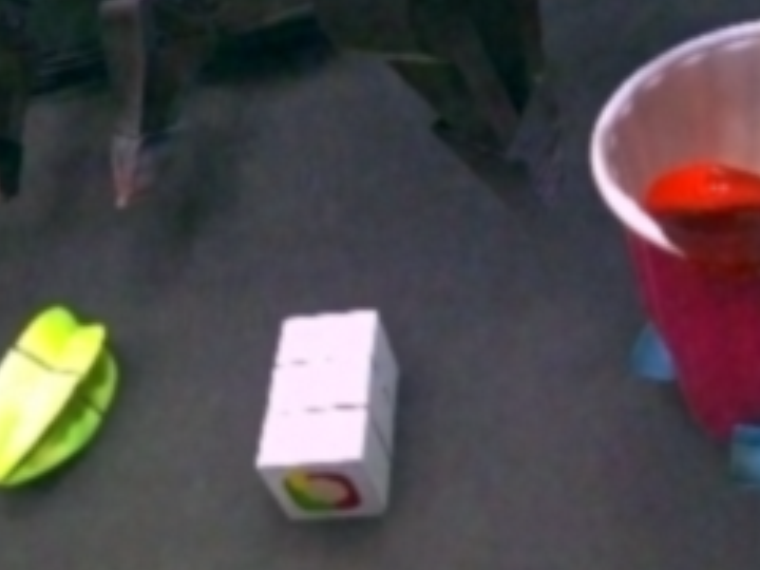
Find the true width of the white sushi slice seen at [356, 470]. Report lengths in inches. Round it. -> 2 in.
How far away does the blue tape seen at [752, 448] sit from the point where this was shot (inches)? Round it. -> 12 in.
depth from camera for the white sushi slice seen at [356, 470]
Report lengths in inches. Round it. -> 12 in.
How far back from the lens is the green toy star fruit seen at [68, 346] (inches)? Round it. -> 16 in.
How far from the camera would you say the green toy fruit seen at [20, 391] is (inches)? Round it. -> 15 in.
